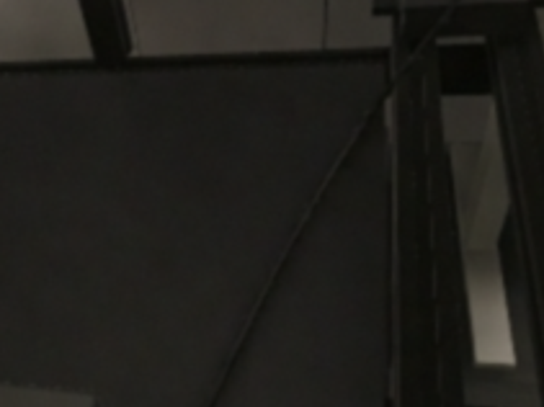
Identify the one closer to the camera: the spot at [109, 385] or the spot at [305, 215]. Reply in plain English.
Answer:
The spot at [109, 385] is nearer.
Check which of the spot at [287, 300] and the spot at [101, 99] is farther from the camera. Reply in plain English.
Answer:
The spot at [101, 99] is farther.
The spot at [112, 372] is how far from the spot at [101, 99], in metres? Reply in plain English.
Answer:
Close to 0.282 m.
Please report the distance between the lens and the spot at [112, 372]. Measure in metres. Reply in plain English.
Answer:
Somewhere near 0.383 m.
